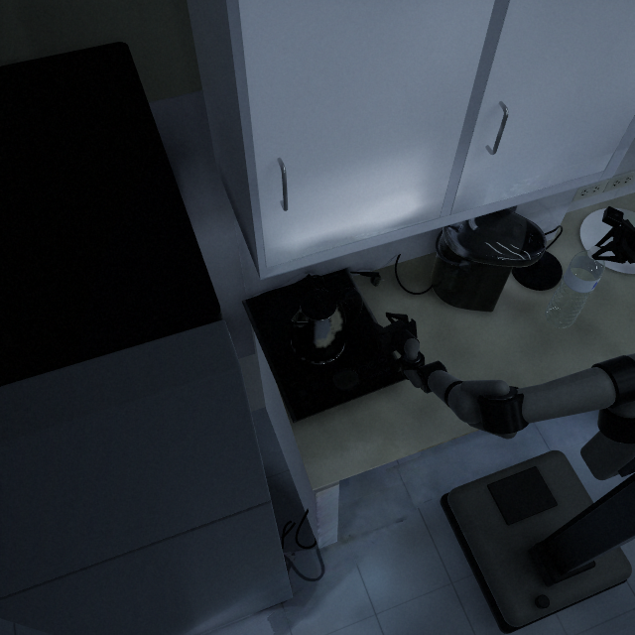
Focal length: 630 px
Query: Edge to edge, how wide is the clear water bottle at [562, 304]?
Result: 0.08 meters
